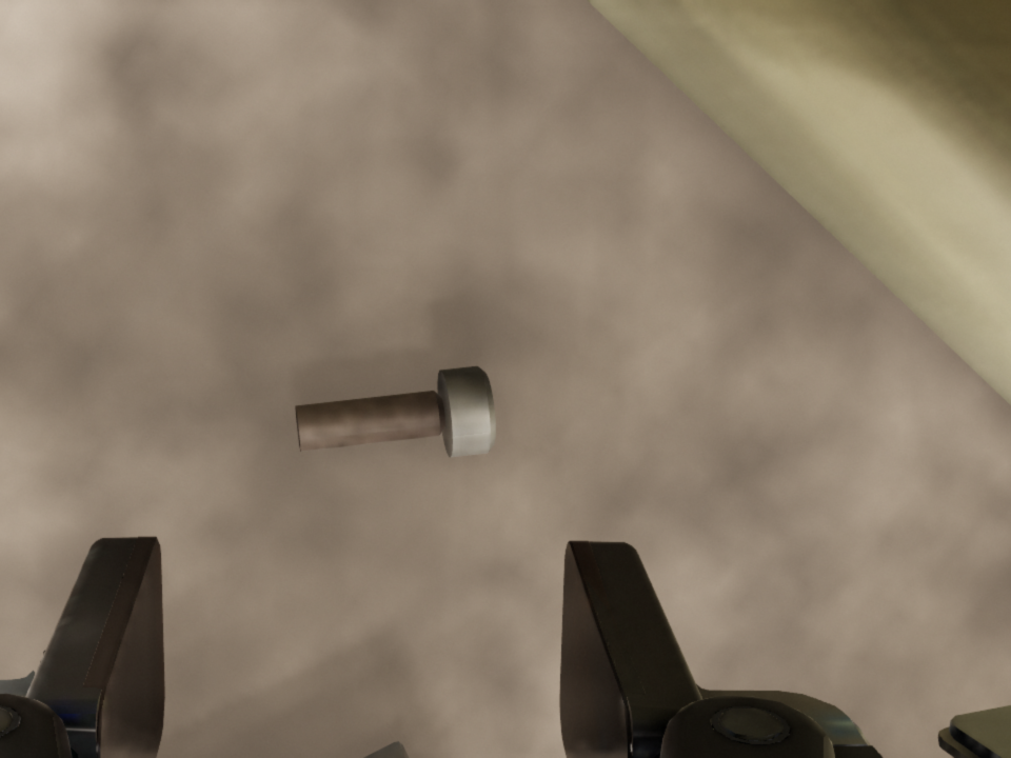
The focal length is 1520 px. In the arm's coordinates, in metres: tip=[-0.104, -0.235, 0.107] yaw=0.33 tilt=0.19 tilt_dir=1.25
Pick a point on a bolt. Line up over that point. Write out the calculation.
Bolt: at (450, 414)
Spot straight below the gripper: (314, 500)
Gap right in the image ≈ 0.017 m
Gap up in the image ≈ 0.013 m
Image right, in the arm's axes = (cos(yaw), sin(yaw)) = (cos(0.33), sin(0.33)) = (0.946, 0.324)
Image up, in the arm's axes = (-sin(yaw), cos(yaw)) = (-0.324, 0.946)
Move = gap right · image right + gap up · image up = 0.017 · (0.946, 0.324) + 0.013 · (-0.324, 0.946) = (0.012, 0.018) m
Goal = tip + move = (-0.104, -0.235) + (0.012, 0.018) = (-0.092, -0.217) m
Length of the move = √(0.012² + 0.018²) = 0.022 m
Lined up to begin with (within 0.02 m)? 0.022 ≥ 0.02, so no
